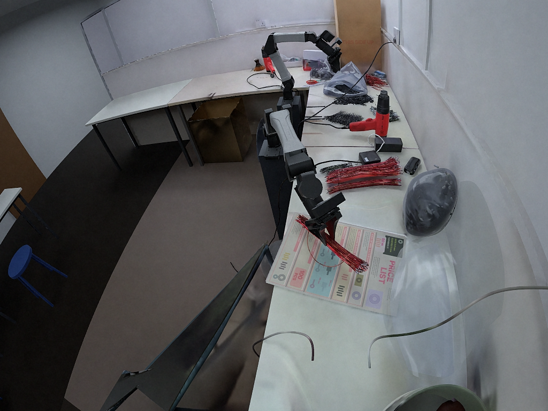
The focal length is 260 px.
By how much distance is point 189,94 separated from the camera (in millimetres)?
2050

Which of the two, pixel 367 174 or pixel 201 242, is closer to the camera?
pixel 367 174

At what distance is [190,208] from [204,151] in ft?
2.09

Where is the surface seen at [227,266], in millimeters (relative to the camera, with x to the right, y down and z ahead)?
(-318, 412, 1733)

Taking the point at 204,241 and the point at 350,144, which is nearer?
the point at 350,144

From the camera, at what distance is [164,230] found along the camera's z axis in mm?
2054

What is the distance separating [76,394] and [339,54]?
278.6cm

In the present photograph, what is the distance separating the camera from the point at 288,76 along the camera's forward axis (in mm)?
1477

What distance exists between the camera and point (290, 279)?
78.5cm

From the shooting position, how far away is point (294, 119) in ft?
5.43

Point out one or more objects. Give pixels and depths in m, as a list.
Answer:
- brown box [212,136]: 2.323 m
- red heat gun [382,111]: 1.081 m

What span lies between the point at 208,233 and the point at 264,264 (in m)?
0.67

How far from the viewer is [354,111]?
1418mm

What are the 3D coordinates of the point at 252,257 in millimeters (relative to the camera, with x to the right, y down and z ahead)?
(-104, 251, 1247)

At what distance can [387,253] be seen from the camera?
783 mm

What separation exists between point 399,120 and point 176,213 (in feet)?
6.08

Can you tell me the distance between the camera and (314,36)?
1253 mm
